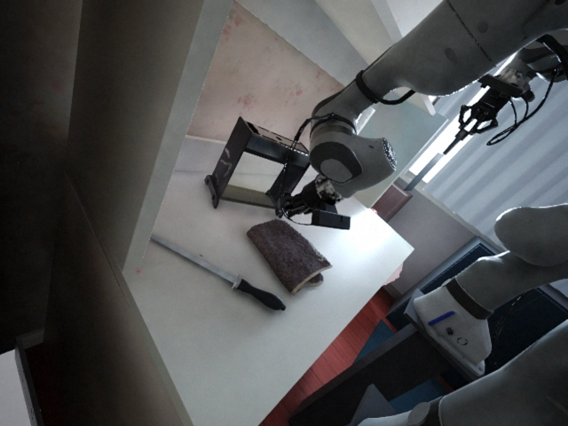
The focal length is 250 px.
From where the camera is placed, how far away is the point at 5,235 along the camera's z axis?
542 millimetres

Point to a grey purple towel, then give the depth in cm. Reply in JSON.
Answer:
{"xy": [308, 265], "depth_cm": 57.0}

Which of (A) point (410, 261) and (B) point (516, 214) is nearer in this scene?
(B) point (516, 214)

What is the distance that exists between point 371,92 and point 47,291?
1.00 metres

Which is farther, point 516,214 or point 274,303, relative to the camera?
point 516,214

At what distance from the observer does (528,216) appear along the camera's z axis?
1.733 ft

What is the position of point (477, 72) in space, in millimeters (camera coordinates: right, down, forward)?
(244, -177, 313)

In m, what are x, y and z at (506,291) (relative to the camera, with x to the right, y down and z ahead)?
(0.531, 0.188, 0.595)

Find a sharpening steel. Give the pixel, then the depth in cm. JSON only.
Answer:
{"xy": [256, 294], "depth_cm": 46.3}

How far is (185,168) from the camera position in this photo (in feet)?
2.22

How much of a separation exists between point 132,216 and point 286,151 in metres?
0.39

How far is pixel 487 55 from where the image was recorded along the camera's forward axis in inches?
11.68

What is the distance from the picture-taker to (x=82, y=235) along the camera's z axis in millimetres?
472

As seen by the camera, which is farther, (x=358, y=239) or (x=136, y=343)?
(x=358, y=239)

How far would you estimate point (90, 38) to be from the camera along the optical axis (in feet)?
1.20

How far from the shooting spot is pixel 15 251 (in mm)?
580

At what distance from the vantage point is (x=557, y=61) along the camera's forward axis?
2.121ft

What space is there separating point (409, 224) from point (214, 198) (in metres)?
2.00

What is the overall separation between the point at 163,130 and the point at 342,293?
0.54 metres
